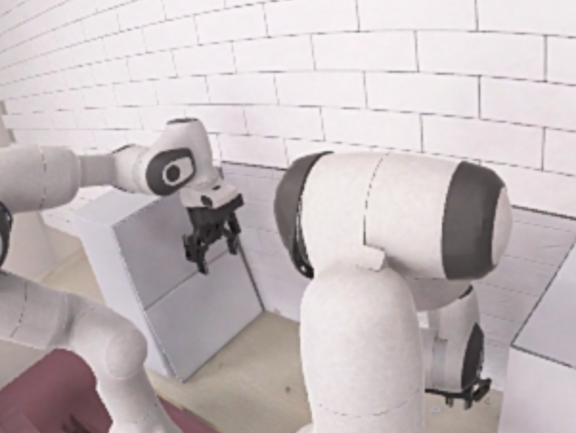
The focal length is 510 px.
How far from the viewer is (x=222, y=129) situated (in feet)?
4.161

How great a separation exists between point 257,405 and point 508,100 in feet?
2.820

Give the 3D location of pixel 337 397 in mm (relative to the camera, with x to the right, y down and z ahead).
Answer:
(39, 147, 393)

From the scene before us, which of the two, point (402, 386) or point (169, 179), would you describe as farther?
point (169, 179)

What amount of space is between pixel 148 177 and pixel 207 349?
582 mm

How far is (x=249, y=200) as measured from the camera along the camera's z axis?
4.313 feet

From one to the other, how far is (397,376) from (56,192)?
629 millimetres

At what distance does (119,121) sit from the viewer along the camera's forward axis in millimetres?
1582

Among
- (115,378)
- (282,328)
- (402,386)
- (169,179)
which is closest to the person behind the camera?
(402,386)

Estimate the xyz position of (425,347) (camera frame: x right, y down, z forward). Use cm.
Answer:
(20.3, 19.3, 71.4)

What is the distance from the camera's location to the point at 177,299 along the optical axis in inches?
49.49

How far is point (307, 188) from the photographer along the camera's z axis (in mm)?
444

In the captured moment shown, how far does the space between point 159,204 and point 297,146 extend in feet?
1.156

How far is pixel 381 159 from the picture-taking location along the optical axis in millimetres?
426

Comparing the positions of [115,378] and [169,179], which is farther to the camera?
[169,179]

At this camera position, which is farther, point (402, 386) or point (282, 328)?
point (282, 328)

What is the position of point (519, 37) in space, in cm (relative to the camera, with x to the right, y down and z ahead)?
(35.3, -29.3, 71.3)

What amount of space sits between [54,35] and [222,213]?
1.162m

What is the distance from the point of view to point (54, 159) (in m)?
0.766

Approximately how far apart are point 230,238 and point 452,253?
2.678 feet

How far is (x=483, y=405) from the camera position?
1005 mm

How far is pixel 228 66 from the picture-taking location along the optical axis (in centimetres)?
116.0

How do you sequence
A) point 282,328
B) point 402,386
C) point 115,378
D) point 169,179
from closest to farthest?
point 402,386, point 115,378, point 169,179, point 282,328
